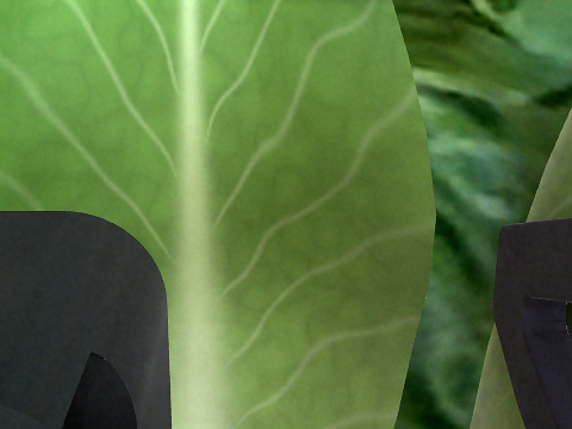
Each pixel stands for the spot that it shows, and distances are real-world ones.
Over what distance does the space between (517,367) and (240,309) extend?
5.8 centimetres

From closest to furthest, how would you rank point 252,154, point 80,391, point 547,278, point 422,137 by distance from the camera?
point 80,391 < point 547,278 < point 422,137 < point 252,154

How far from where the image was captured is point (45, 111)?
142mm

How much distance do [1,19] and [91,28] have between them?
0.045ft

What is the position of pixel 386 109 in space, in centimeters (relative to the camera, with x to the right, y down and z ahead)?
(1.5, -1.6, 13.6)

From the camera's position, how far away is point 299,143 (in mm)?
148

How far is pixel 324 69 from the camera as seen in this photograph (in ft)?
0.46

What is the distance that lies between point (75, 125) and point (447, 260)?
0.09m

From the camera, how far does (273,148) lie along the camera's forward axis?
0.15 m

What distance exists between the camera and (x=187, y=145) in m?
0.15

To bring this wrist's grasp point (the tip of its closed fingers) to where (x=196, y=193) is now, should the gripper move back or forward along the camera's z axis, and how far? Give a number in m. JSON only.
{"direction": "forward", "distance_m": 0.024}

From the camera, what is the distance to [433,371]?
0.20m

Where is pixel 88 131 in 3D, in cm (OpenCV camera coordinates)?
(-3.2, -1.4, 14.7)

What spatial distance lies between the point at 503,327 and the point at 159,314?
0.09m

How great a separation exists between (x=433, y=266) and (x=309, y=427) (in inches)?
1.90

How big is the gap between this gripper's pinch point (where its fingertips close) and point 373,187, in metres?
0.03

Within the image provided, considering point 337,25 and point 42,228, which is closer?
point 42,228

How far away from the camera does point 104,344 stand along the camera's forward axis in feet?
0.14

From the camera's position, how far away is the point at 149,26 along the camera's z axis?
0.14m

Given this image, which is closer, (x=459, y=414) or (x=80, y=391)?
(x=80, y=391)

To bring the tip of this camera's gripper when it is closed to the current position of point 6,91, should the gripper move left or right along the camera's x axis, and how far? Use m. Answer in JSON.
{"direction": "left", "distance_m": 0.030}

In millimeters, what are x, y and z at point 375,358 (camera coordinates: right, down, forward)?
(15, 24, 152)

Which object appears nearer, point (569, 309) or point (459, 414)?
point (569, 309)

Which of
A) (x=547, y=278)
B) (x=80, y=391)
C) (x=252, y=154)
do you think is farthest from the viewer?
(x=252, y=154)

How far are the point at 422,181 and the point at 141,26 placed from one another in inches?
2.04

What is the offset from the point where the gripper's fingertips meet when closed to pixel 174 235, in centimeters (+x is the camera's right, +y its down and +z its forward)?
(-0.7, -0.4, 2.6)

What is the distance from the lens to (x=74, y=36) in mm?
141
